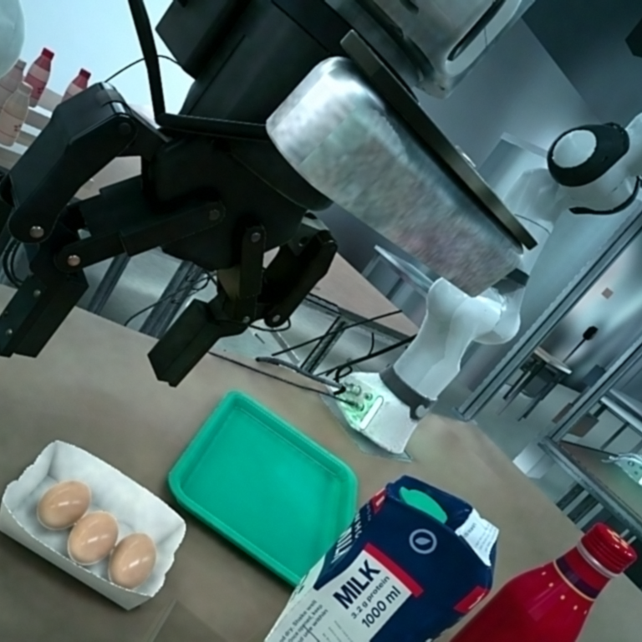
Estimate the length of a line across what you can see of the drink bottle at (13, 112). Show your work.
Actual size ≈ 15.3 cm
Endpoints: (1, 143), (26, 82)
Apparent size = √((26 − 1)² + (143 − 82)²) = 66 px
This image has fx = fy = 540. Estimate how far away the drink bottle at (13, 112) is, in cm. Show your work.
Depth = focal length × actual size / apparent size = 540 × 15.3 / 66 = 125.2 cm
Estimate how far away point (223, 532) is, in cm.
62.9
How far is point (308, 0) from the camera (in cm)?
17.7
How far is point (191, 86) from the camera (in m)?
0.210
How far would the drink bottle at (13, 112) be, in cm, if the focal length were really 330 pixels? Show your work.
Depth = focal length × actual size / apparent size = 330 × 15.3 / 66 = 76.5 cm
